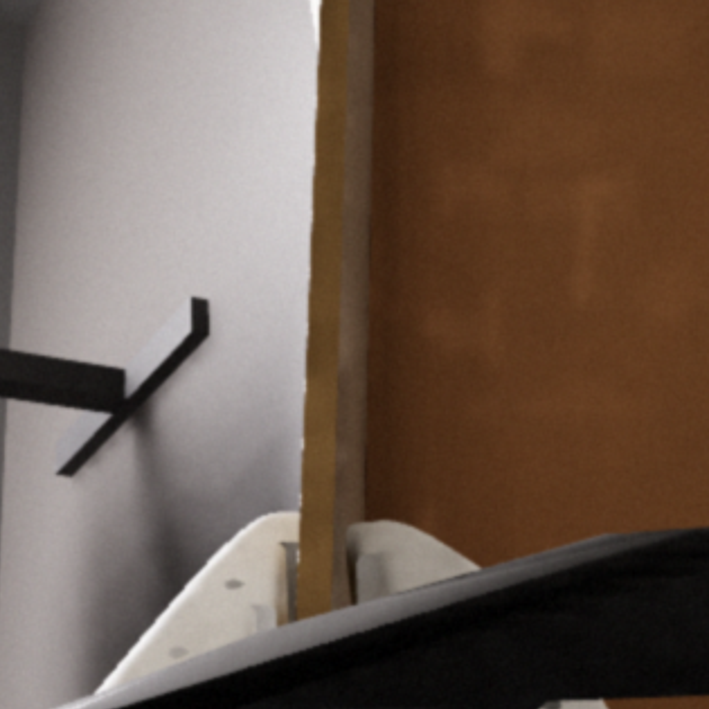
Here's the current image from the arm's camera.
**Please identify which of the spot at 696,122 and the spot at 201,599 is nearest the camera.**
spot at 201,599

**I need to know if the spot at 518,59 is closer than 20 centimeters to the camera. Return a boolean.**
false

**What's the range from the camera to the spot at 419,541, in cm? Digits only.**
15.0

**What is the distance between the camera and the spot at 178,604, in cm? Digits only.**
14.2

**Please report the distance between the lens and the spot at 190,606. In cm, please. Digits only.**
14.1

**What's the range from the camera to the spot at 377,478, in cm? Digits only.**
23.5

